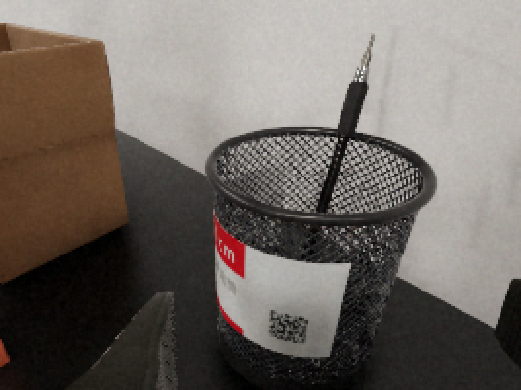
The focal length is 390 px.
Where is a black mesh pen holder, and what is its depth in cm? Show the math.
Location: (293, 336)
Edge pixels: (214, 262), (400, 262)
Size in the image = 400 − 214 = 186 px
True size ≈ 7.4 cm
Depth = focal length × true size ÷ size in the image = 390 × 7.4 ÷ 186 = 15.5 cm
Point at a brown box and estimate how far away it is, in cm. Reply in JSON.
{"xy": [49, 133], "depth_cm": 23.1}
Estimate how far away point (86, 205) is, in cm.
27.1
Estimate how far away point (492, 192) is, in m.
0.22
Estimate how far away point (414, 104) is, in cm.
23.5
